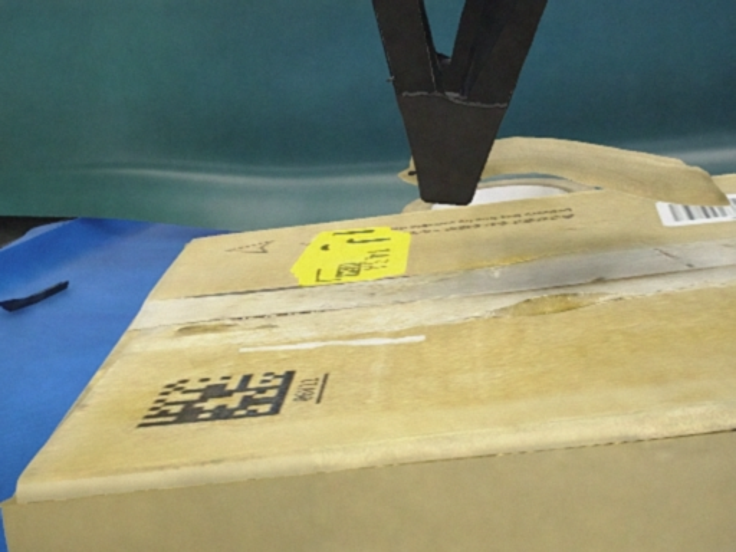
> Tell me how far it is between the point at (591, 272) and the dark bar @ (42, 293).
About 53.8cm.
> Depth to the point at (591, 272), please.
About 32.3cm.
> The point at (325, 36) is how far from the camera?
About 84.9cm.
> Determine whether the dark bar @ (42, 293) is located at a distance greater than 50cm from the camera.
Yep.
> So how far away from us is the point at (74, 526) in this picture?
About 22.1cm.
